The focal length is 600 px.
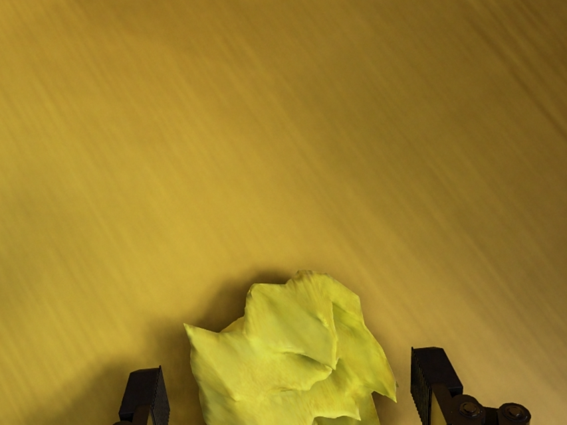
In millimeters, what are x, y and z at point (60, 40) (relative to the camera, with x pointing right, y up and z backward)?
(-84, 65, -225)

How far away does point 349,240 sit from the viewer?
0.21 m

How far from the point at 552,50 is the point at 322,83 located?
0.285 feet

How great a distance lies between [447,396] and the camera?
0.15 metres

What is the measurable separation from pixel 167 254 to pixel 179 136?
1.70 inches

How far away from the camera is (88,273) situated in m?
0.20

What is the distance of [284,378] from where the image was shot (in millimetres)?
161

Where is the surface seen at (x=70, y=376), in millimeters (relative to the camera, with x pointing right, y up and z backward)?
(-70, -54, -196)

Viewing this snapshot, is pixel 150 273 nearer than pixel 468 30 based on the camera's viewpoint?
Yes

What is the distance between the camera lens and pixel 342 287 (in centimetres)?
18.0

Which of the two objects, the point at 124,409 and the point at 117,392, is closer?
the point at 124,409

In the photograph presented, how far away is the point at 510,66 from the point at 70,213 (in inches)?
6.62

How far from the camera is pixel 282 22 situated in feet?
0.75

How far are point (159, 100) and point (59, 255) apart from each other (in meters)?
0.07

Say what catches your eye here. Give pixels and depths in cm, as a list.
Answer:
- yellow crumpled paper [307,346]: 16.3 cm

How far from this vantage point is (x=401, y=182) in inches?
8.45

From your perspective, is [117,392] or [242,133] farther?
[242,133]

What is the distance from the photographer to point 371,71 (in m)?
0.23
